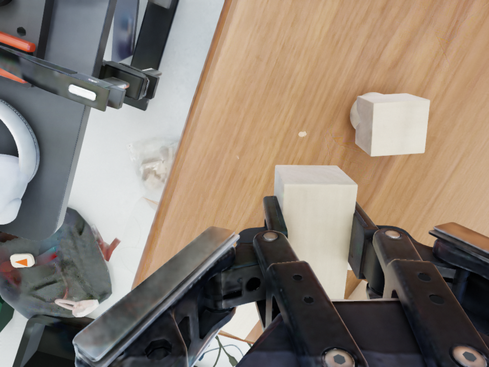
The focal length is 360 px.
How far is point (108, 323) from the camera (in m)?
0.079
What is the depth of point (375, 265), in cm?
12.6
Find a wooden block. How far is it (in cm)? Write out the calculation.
Position in the image: (396, 114)
Opposite edges: (357, 124), (427, 124)
Size in pixels = 427 - 357 = 70 px
Actual size ≈ 3.8 cm
Depth = focal length × actual size / size in pixels = 360 × 3.8 / 70 = 19.5 cm
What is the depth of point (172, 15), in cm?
86.4
